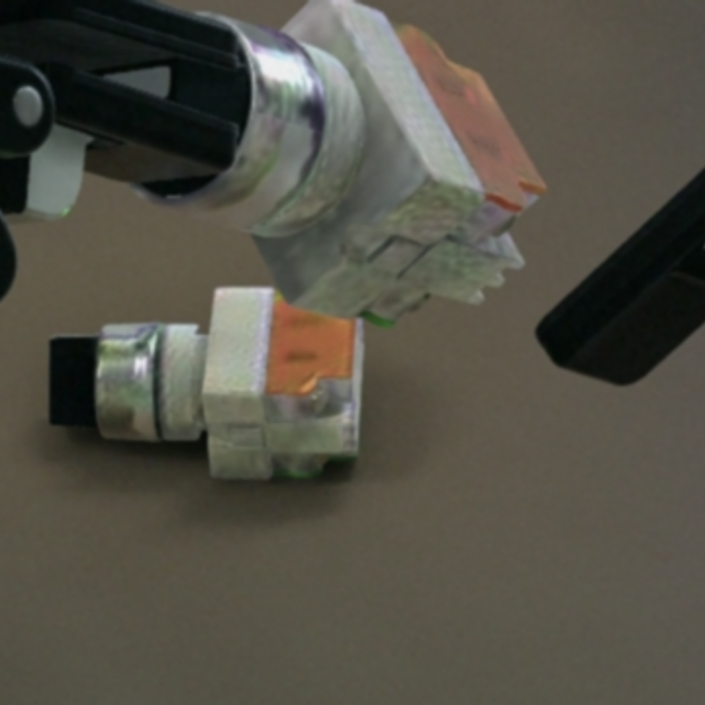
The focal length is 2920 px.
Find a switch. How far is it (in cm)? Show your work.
Location: (304, 390)
Edges: (48, 383), (360, 383)
Span in the image = 360 - 48 = 312 px
Real span ≈ 7.6 cm
Depth = focal length * real span / span in the image = 2920 * 7.6 / 312 = 71.1 cm
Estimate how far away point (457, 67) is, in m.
0.44
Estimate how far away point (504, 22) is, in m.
0.82
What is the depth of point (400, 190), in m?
0.41
